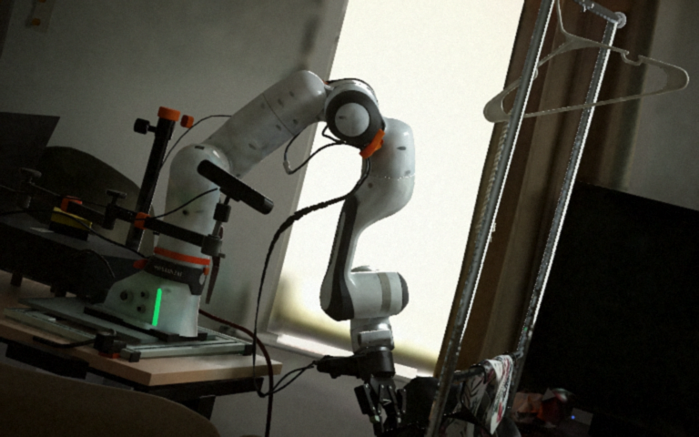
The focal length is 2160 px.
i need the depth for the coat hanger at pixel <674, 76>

About 4.18 m

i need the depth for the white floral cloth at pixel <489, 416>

About 4.42 m

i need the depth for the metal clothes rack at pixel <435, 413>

About 4.08 m

